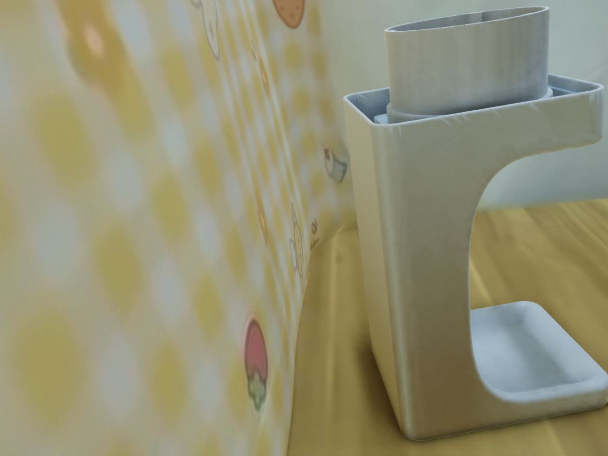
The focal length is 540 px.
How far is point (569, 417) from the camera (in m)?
0.322
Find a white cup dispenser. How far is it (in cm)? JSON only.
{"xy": [423, 330], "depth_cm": 29.3}
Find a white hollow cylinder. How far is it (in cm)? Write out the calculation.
Location: (459, 65)
Endpoints: (387, 73), (548, 52)
Size in the image = sqrt((548 - 387)^2 + (73 - 52)^2) = 162 px
True size ≈ 7.8 cm
Depth = focal length * true size / size in the image = 540 * 7.8 / 162 = 26.0 cm
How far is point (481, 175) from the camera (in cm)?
26.3
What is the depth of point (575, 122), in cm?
25.7
